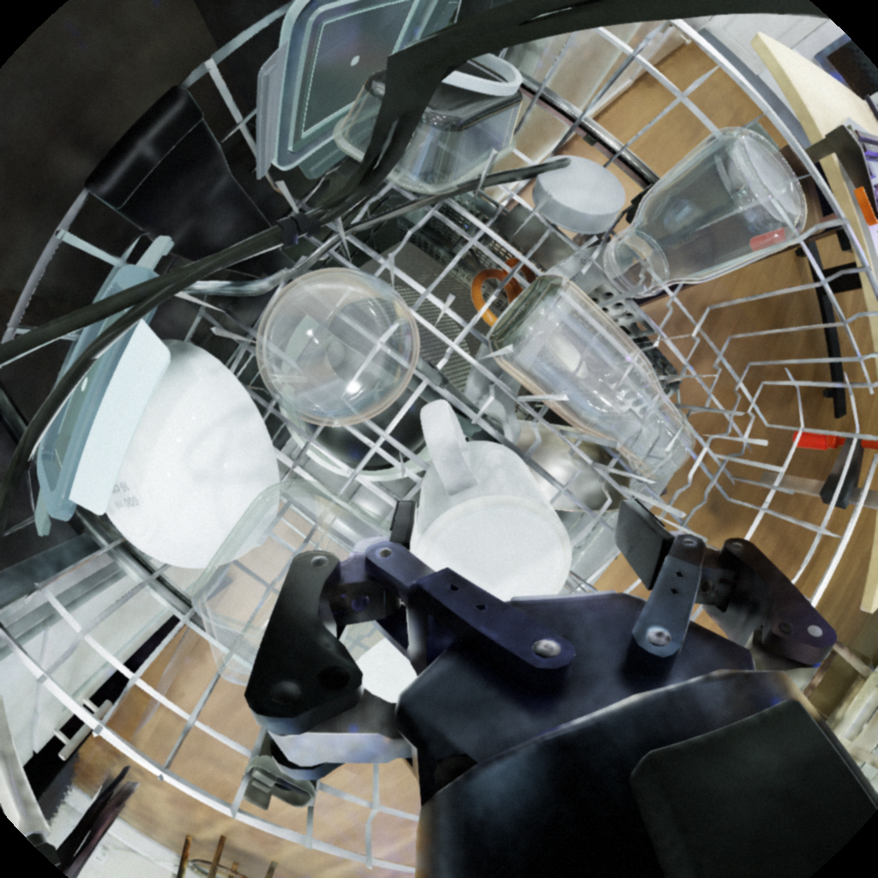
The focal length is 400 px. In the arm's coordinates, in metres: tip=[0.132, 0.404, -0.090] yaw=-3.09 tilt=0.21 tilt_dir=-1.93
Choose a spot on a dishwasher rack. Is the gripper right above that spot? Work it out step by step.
Dishwasher rack: at (484, 398)
Going straight down, the gripper lands at: (510, 503)
Gap right in the picture ≈ 0.017 m, after correcting for the viewing angle (in raw pixels, the point is left of the landing spot)
Gap up in the picture ≈ 0.051 m
Picture right, in the arm's axes = (cos(yaw), sin(yaw)) = (cos(-3.09), sin(-3.09)) = (-0.999, -0.052)
Picture up, in the arm's axes = (-sin(yaw), cos(yaw)) = (0.052, -0.999)
Move = gap right * picture right + gap up * picture up = 0.017 * (-0.999, -0.052) + 0.051 * (0.052, -0.999) = (-0.014, -0.052) m
Goal = tip + move = (0.132, 0.404) + (-0.014, -0.052) = (0.118, 0.352) m
Distance to move = sqrt((-0.014)^2 + (-0.052)^2) = 0.054 m
Lined up (within 0.02 m)? 0.054 >= 0.02, so no
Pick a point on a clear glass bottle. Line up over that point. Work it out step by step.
Clear glass bottle: at (730, 213)
Going straight down, the gripper lands at: (510, 503)
Gap right in the picture ≈ 0.112 m
Gap up in the picture ≈ 0.147 m
Picture right, in the arm's axes = (cos(yaw), sin(yaw)) = (cos(-3.09), sin(-3.09)) = (-0.999, -0.052)
Picture up, in the arm's axes = (-sin(yaw), cos(yaw)) = (0.052, -0.999)
Move = gap right * picture right + gap up * picture up = 0.112 * (-0.999, -0.052) + 0.147 * (0.052, -0.999) = (-0.104, -0.153) m
Goal = tip + move = (0.132, 0.404) + (-0.104, -0.153) = (0.028, 0.251) m
Distance to move = sqrt((-0.104)^2 + (-0.153)^2) = 0.185 m
Already lined up (within 0.02 m)? 0.185 >= 0.02, so no
